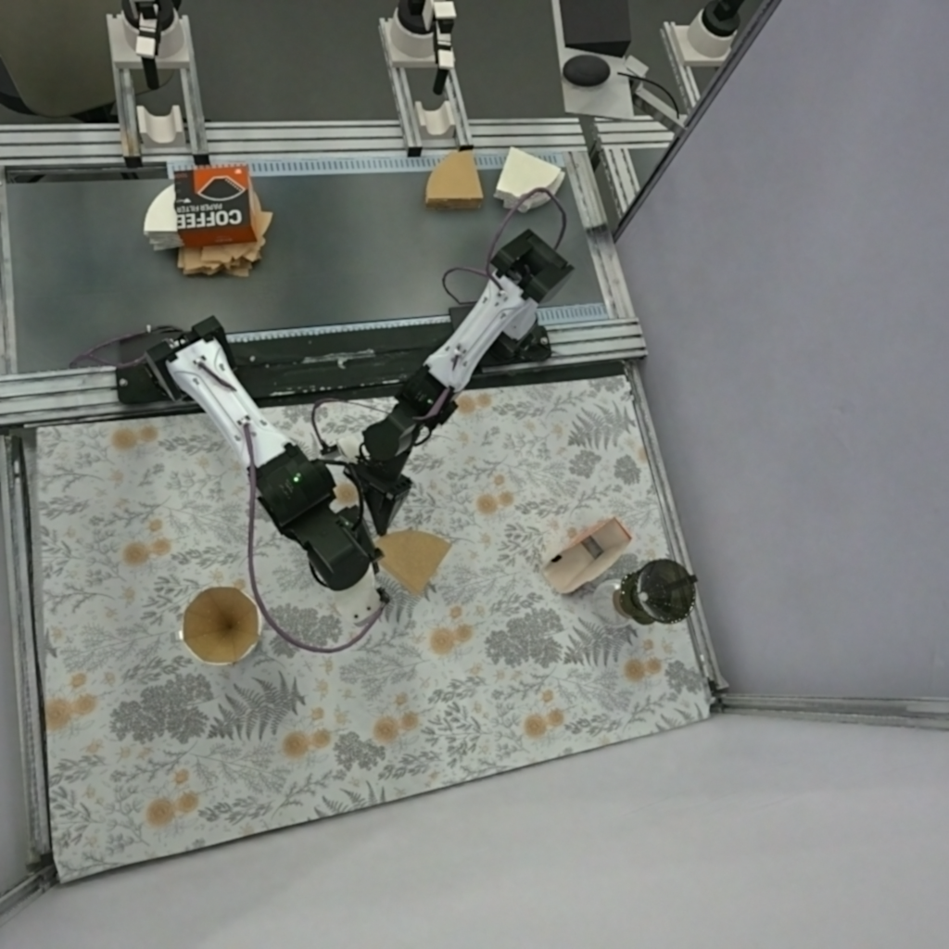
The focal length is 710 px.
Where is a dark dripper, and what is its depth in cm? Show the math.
Position in the image: (660, 581)
Edges: (620, 591), (695, 591)
Span in the image = 695 − 620 = 75 px
Real span ≈ 12.3 cm
Depth = focal length × real span / span in the image = 710 × 12.3 / 75 = 116.4 cm
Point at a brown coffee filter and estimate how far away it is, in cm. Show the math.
Position in the image: (224, 614)
Edges: (193, 599), (247, 650)
Span in the image = √((247 − 193)² + (650 − 599)²) = 74 px
Real span ≈ 10.4 cm
Depth = focal length × real span / span in the image = 710 × 10.4 / 74 = 99.8 cm
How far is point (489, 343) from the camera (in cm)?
104.8
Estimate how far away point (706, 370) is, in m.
1.320
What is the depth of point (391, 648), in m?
1.239
